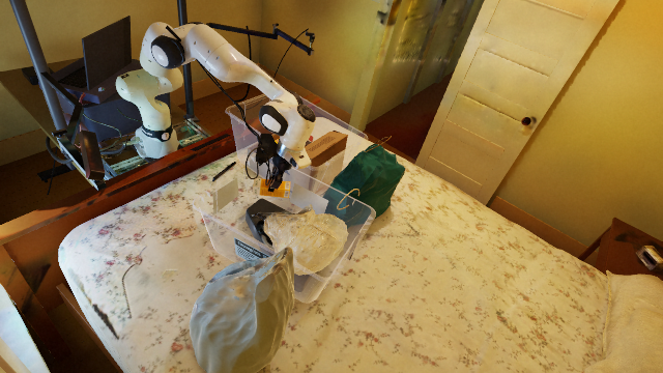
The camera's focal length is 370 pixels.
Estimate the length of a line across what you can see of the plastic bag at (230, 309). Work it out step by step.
Actual span ≈ 29.2 cm
Endpoints: (192, 309), (292, 309)
Span in pixels = 292 - 192 = 100 px
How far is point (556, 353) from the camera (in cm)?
130.7
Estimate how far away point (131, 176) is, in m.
1.445
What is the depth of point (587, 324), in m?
1.415
